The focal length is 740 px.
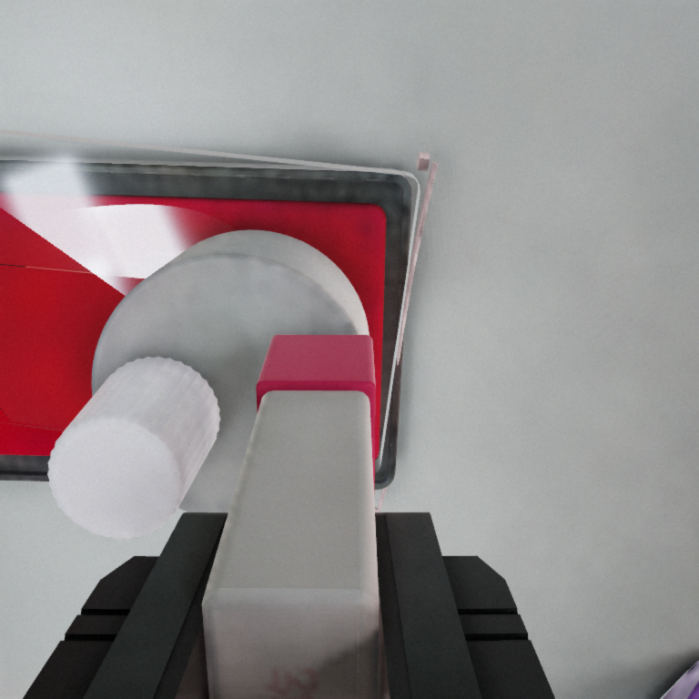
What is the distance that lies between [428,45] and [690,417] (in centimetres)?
12.0

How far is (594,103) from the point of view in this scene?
6.92 inches

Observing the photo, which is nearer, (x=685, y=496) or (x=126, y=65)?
(x=126, y=65)

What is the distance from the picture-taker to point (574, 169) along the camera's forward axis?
0.181m

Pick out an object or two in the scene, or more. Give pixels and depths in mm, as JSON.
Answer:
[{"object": "stamp", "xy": [265, 622], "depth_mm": 61}]

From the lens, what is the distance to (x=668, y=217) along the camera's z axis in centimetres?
18.5

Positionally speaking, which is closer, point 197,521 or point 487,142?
point 197,521

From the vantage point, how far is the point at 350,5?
169 millimetres

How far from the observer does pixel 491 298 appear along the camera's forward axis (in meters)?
0.192

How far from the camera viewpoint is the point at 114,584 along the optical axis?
2.99 inches

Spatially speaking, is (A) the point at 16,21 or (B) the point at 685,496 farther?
(B) the point at 685,496

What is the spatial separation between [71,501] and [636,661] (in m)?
0.190

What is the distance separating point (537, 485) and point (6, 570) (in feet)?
0.513

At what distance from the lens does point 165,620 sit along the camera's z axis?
0.206 ft

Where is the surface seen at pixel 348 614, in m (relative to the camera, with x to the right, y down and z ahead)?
(0.000, 0.022, 0.061)

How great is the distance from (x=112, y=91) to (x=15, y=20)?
0.025 meters

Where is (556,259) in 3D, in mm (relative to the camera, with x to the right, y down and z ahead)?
(52, -23, 188)

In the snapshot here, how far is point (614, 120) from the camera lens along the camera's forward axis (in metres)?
0.177
